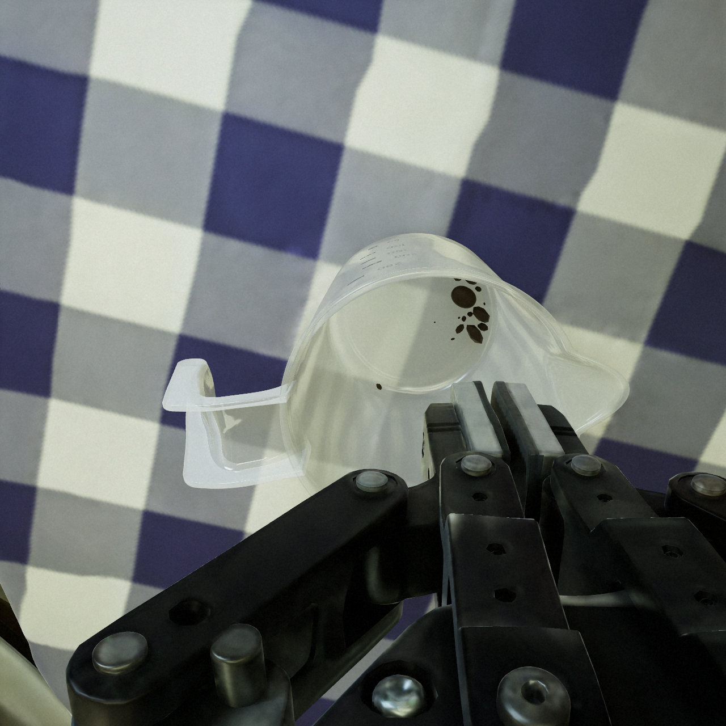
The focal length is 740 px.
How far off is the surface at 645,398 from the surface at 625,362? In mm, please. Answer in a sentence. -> distance from the surface at 625,362 to the surface at 645,398 is roughly 18 mm
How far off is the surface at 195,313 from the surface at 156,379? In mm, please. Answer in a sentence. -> distance from the surface at 156,379 to the surface at 195,313 is roughly 32 mm
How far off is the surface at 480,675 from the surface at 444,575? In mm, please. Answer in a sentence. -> distance from the surface at 444,575 to the surface at 480,675 is roughly 34 mm
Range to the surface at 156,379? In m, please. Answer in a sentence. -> The distance between the lens and the surface at 156,379 is 0.289 m.
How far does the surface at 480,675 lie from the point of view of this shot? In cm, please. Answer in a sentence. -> Seen from the camera, the surface at 480,675 lies at a depth of 7.3 cm.
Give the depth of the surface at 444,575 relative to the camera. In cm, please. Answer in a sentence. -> The surface at 444,575 lies at roughly 10.7 cm from the camera.
